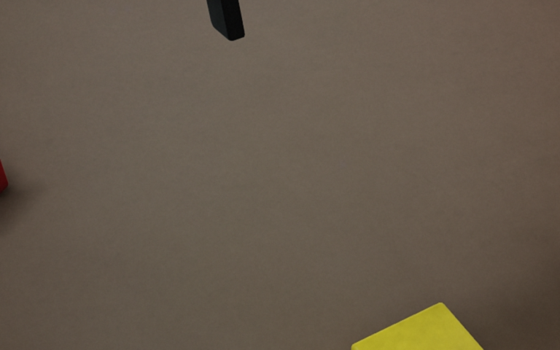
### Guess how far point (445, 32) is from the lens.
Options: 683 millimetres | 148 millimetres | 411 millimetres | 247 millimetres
683 millimetres

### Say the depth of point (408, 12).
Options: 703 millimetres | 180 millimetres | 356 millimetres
703 millimetres

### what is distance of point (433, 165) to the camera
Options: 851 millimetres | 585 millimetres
585 millimetres

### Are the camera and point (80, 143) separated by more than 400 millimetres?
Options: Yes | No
Yes

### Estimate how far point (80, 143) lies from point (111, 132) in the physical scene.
21 millimetres

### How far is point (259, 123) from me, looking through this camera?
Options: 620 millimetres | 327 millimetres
620 millimetres

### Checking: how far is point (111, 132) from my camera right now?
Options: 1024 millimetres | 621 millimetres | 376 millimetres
621 millimetres

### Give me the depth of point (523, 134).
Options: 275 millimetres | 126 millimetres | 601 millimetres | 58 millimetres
601 millimetres

